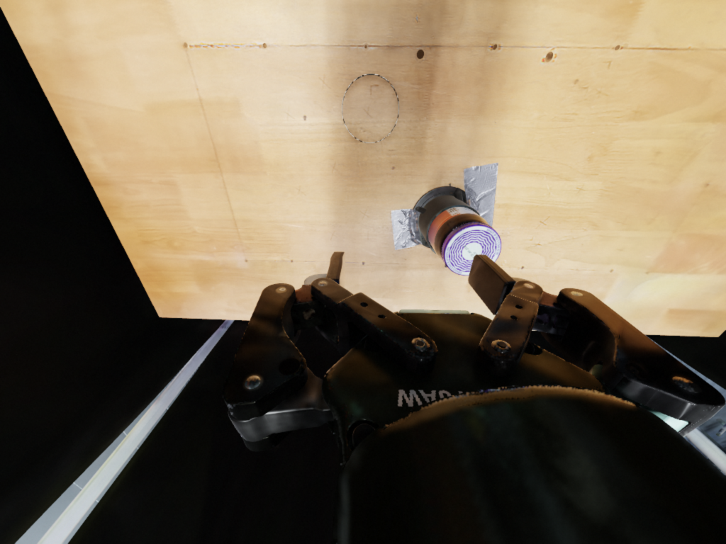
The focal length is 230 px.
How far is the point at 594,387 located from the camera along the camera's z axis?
71 millimetres

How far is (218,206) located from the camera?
39.6 cm

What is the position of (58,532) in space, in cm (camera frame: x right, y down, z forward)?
(-46.1, 39.4, 35.5)

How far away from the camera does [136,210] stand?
1.328 ft

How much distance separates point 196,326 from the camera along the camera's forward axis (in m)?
0.611

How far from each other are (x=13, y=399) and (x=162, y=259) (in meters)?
0.267

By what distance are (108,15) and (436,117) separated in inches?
16.84

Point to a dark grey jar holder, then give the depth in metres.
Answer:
(407, 230), 0.404 metres

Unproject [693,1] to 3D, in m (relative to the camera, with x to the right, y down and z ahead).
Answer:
(0.373, -0.305, 0.265)

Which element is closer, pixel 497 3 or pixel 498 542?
pixel 498 542

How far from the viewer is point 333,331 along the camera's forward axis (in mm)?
115

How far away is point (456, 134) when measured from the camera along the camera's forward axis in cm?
33.4

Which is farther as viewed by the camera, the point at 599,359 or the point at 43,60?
the point at 43,60

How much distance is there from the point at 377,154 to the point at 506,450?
375 mm

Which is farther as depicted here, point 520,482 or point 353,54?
point 353,54

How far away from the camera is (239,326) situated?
833 mm

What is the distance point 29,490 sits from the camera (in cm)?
36.6

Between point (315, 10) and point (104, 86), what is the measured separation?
1.007ft
